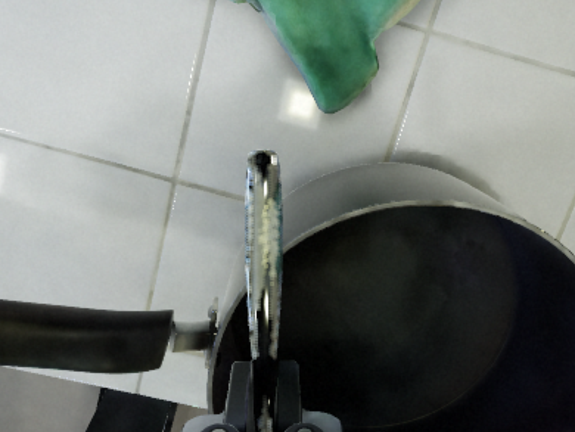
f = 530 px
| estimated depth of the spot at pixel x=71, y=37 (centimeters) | 27.5 |
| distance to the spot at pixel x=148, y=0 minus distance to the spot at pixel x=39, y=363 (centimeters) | 6.3 |
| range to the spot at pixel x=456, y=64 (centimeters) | 28.4 |
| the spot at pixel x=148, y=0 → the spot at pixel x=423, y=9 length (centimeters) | 14.1 |
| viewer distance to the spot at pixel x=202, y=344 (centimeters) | 24.2 |
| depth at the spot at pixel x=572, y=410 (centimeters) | 26.5 |
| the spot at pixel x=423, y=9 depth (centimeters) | 27.6 |
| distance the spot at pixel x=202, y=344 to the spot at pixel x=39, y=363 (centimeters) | 6.8 |
